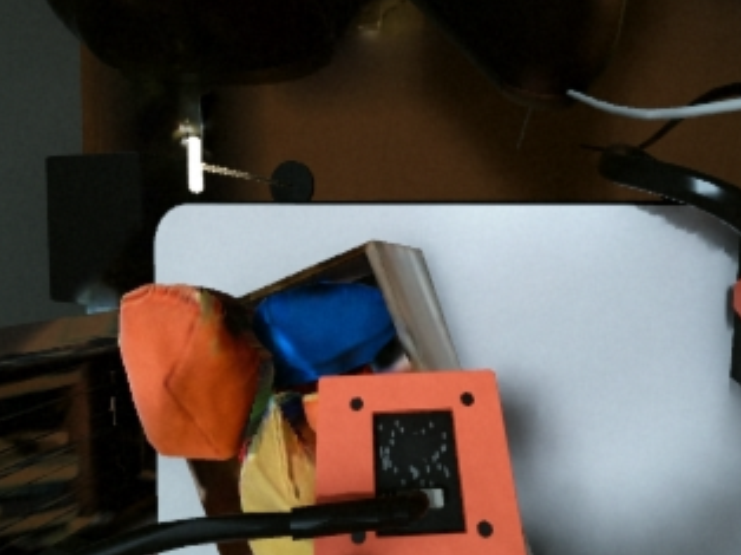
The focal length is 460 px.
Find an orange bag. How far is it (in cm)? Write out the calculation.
Pixel: (175, 348)
Endpoints: (177, 283), (224, 460)
Span in pixels = sqrt((224 - 177)**2 + (460 - 283)**2) = 183 px
Real span ~ 8.2 cm
Depth = focal length * real span / span in pixels = 460 * 8.2 / 183 = 20.6 cm
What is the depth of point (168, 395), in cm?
20.1
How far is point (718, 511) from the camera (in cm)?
23.0
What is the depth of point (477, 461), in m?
0.108
